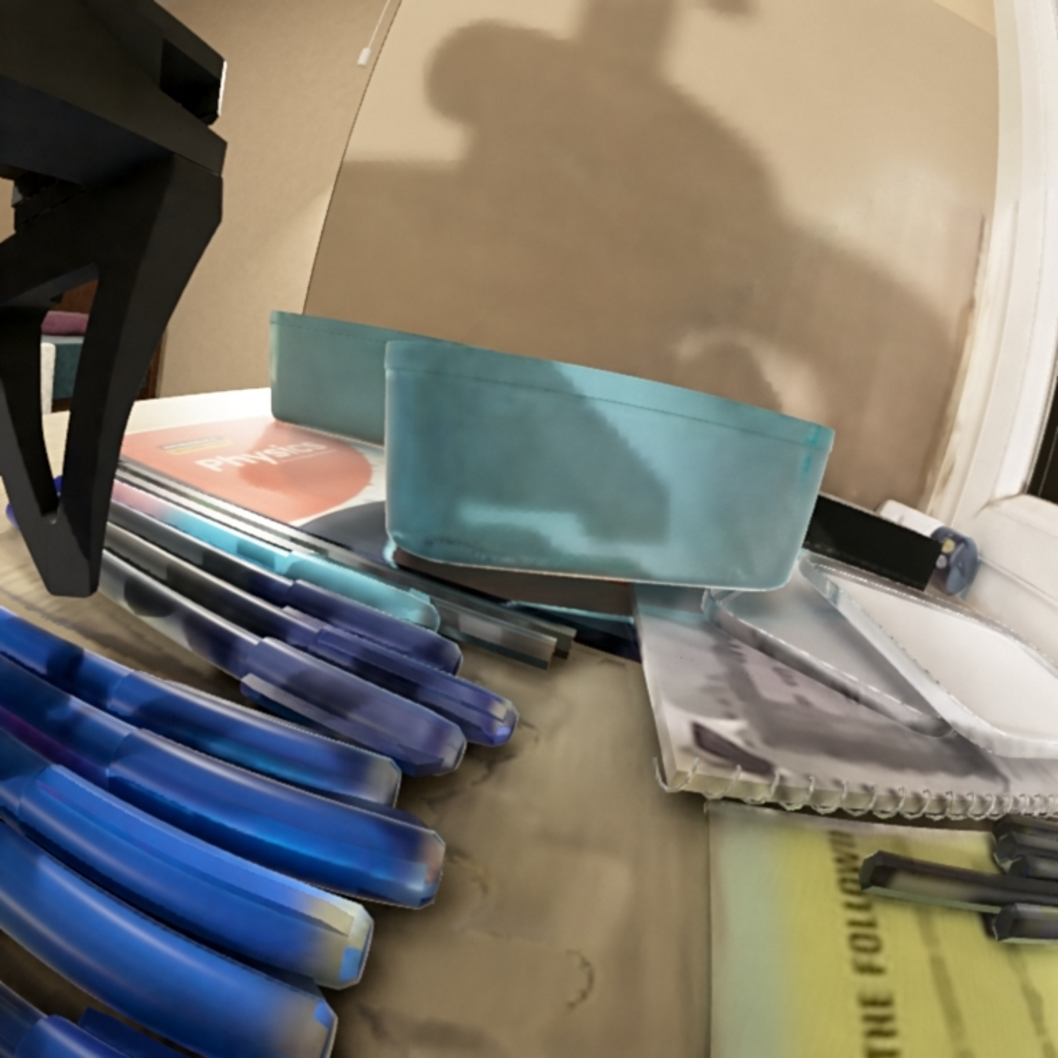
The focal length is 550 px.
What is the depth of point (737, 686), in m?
0.119
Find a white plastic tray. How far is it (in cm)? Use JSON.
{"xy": [981, 661], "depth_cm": 16.3}
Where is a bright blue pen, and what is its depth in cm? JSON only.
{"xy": [222, 1000], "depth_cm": 3.1}
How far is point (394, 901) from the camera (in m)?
0.056
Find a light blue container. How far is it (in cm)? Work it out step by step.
Pixel: (628, 444)
Endpoints: (586, 576), (612, 372)
Span in the image = √((612 - 586)² + (576 - 372)²) = 206 px
True span ≈ 5.4 cm
Depth = focal length × true span / span in the image = 550 × 5.4 / 206 = 14.4 cm
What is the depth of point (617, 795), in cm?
9.3
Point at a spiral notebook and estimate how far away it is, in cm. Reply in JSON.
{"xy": [809, 748], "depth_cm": 9.9}
